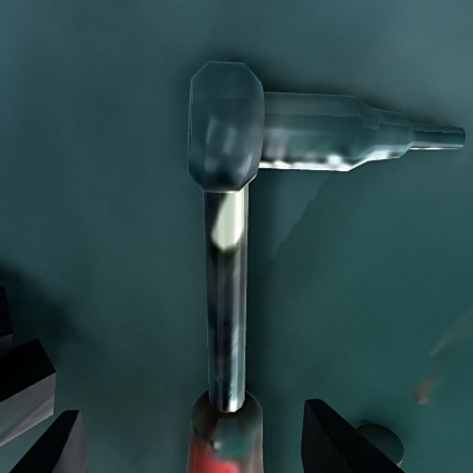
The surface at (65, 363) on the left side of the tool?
Yep.
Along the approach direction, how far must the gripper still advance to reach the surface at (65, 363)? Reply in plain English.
The along-axis distance from the fingertips to the surface at (65, 363) works out to 8.6 centimetres.
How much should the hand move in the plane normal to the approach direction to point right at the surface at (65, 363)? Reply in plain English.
The alignment correction needed for the surface at (65, 363) in the tool frame is 4.3 centimetres left and 5.3 centimetres down.
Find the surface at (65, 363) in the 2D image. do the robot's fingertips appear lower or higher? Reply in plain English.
The robot's fingertips are lower in the 2D image.
